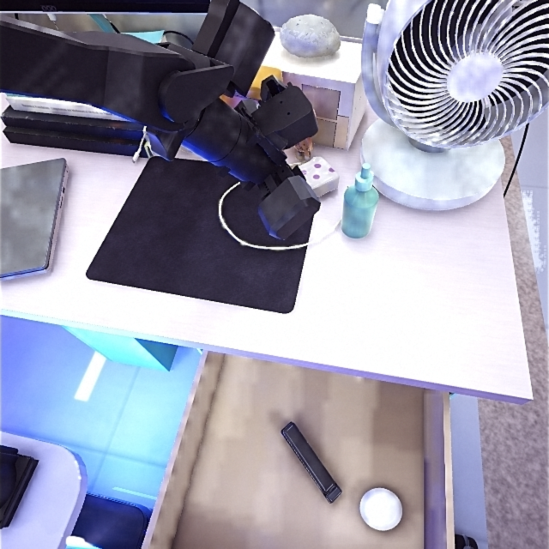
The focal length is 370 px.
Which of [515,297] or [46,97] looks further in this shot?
[515,297]

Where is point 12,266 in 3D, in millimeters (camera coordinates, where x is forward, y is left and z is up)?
(522, 365, 11)

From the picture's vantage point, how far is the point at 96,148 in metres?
0.659

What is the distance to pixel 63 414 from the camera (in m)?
1.177

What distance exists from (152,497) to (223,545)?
636 mm

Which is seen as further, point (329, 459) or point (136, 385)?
point (136, 385)

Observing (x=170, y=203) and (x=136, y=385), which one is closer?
(x=170, y=203)

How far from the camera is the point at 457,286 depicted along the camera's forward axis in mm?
476

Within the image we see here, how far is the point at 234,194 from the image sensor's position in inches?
23.07

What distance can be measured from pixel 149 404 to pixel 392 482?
85.3 centimetres

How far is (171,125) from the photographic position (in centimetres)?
29.7

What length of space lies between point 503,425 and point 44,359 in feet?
4.796

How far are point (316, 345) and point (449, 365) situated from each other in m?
0.152

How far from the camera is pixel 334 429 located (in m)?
0.584

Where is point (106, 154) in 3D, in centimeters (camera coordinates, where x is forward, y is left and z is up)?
(66.3, 29.7, 21.2)

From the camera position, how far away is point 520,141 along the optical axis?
1655 millimetres

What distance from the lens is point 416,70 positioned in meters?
0.395
